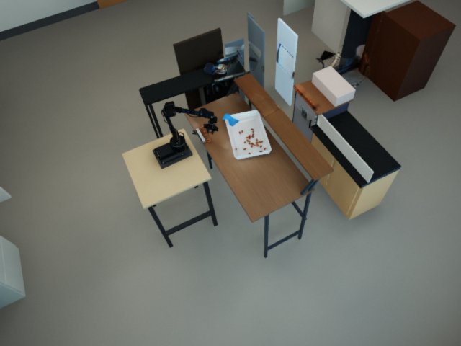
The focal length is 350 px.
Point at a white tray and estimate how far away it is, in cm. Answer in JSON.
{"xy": [235, 127], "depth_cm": 243.7}
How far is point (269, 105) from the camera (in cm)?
237.2
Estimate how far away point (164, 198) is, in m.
2.208
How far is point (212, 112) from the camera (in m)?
2.187
